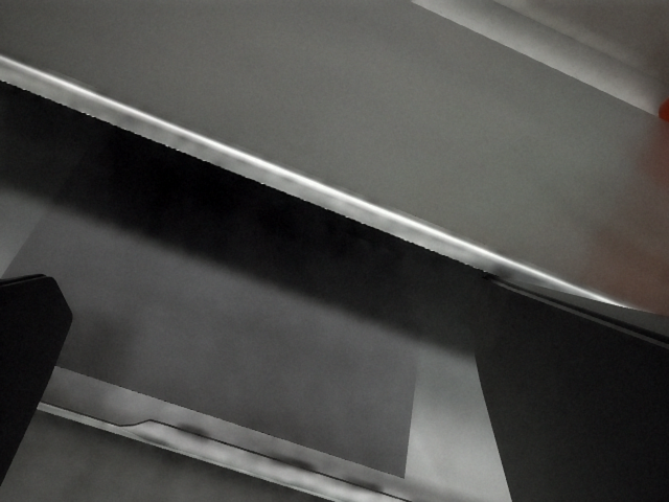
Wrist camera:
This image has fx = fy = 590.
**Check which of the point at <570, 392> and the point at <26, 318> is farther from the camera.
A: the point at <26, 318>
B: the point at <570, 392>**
A

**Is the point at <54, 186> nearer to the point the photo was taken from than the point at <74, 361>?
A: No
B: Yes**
A

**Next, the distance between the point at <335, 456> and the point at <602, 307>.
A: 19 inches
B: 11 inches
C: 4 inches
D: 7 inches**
C

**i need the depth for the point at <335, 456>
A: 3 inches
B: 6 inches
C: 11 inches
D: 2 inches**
B

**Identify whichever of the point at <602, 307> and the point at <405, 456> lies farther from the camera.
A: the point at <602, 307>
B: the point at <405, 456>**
B

